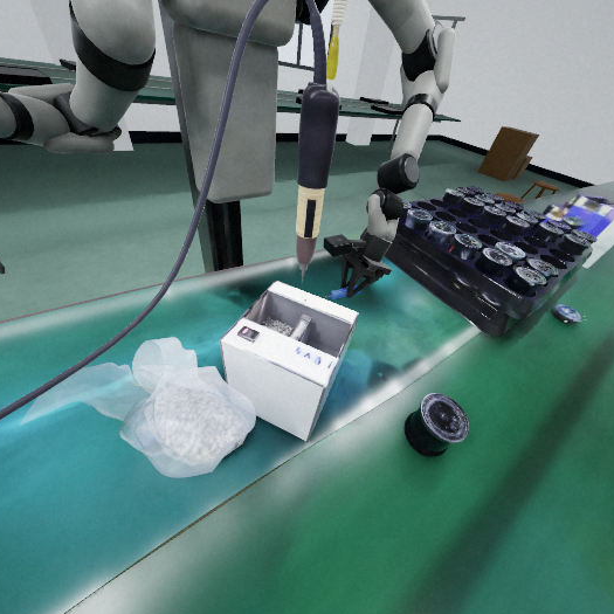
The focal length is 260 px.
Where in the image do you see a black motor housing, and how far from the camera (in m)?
(430, 419), 0.376 m

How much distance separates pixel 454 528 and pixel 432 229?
628 millimetres

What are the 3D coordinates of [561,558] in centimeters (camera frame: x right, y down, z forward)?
(33.7, 32.9, 33.4)

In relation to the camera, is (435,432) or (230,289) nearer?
(435,432)

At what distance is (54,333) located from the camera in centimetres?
49.0

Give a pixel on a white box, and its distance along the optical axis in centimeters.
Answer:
[290,390], 32.3 centimeters

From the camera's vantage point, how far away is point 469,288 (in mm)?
631

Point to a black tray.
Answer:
(468, 302)

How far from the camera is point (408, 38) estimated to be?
0.483m

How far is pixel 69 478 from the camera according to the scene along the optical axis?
0.347 meters

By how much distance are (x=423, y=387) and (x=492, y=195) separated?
36.46 inches

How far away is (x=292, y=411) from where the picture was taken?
1.165ft

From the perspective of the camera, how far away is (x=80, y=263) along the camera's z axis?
1.738m

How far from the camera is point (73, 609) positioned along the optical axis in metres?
0.278

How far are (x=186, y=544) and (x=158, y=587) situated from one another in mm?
37

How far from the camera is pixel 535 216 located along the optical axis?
859mm

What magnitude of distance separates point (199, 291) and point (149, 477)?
14.13 inches

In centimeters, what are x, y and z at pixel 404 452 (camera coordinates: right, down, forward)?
(15.6, 22.6, 40.9)

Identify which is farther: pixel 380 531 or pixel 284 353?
pixel 380 531
